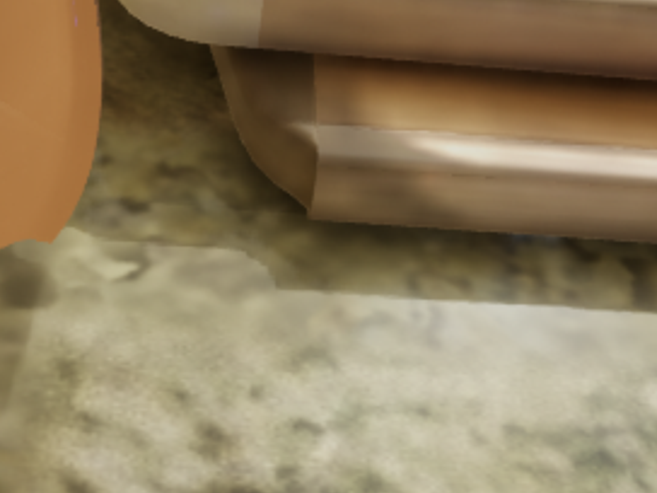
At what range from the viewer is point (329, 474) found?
0.23 meters

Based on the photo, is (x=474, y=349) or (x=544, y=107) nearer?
(x=474, y=349)

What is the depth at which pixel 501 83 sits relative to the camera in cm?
28.7

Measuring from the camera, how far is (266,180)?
28.2 cm

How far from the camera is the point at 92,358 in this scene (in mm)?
244

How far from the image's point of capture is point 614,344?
0.861 feet

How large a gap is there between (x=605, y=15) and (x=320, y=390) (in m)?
0.09

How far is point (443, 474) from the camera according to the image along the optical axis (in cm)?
23.6

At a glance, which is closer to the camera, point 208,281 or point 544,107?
point 208,281

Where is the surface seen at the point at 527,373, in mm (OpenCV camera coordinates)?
(34, 22, 255)

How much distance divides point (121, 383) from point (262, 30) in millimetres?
77

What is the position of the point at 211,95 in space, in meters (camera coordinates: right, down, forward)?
(-0.024, -0.031, 0.299)

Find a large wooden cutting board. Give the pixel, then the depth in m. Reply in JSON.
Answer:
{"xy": [481, 136], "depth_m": 0.274}

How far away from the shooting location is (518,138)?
27.5 cm

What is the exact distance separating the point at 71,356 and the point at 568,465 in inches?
3.30

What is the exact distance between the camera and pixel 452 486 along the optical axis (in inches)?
9.24

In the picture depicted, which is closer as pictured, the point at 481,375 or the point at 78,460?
the point at 78,460
